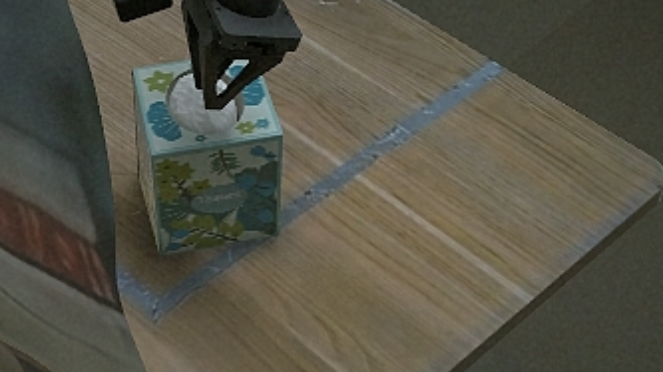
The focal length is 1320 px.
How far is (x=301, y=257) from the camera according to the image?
1190 millimetres

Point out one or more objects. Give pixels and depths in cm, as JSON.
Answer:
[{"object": "floral tissue carton", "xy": [190, 207], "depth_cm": 114.5}]

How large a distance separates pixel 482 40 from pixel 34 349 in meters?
2.263

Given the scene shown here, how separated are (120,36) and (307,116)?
0.231 metres

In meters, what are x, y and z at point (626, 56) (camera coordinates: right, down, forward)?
(0.591, -0.259, 2.723)

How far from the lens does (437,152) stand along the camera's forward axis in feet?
4.227

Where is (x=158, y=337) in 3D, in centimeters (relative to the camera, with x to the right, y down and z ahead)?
(-14.9, 13.0, 112.2)

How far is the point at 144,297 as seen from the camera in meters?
1.151

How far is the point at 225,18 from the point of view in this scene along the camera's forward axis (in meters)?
0.980

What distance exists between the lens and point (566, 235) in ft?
4.003

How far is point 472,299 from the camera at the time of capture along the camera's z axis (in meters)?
1.165

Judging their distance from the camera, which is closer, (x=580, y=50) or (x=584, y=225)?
(x=584, y=225)

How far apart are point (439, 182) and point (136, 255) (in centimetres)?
29.6

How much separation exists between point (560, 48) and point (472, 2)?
0.718 feet

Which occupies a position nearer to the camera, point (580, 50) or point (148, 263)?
point (148, 263)

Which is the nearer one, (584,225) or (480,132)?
(584,225)

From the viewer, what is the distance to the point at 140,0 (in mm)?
953

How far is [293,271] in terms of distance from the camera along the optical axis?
117.8 cm
